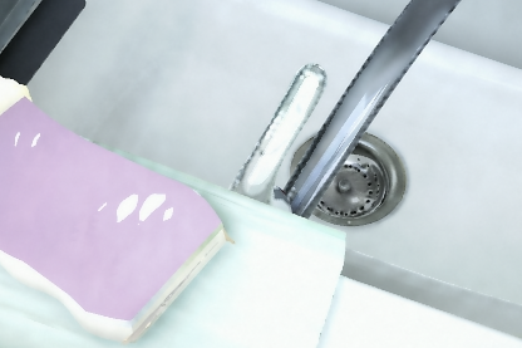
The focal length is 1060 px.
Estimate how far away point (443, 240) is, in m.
1.000
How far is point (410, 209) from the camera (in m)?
1.020
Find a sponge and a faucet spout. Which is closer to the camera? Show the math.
Sponge: at (128, 268), depth ≈ 42.8 cm
Faucet spout: at (419, 19), depth ≈ 71.3 cm
Compare the depths: 42.8 < 71.3
Answer: sponge
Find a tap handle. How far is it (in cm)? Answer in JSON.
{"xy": [294, 117], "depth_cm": 60.4}
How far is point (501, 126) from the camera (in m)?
1.089
